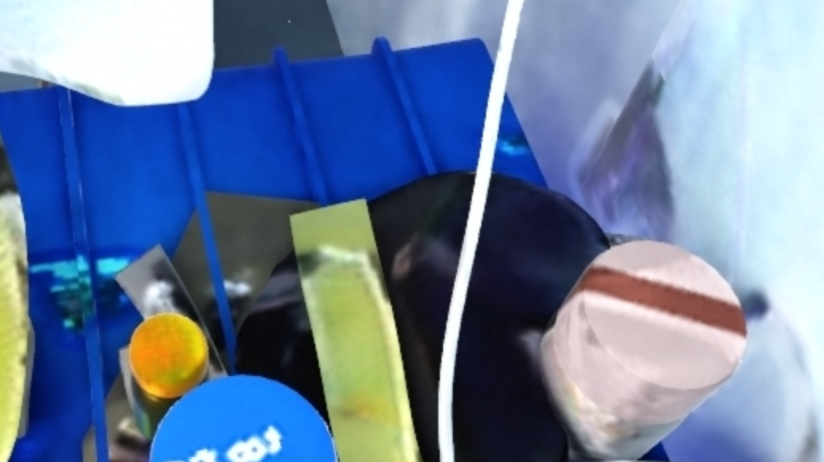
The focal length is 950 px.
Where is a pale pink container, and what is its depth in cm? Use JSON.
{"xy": [641, 321], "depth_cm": 45.2}
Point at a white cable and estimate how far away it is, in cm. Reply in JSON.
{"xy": [512, 13], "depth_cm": 40.8}
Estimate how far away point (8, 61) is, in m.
0.382
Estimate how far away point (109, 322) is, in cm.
54.7
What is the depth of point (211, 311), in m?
0.549
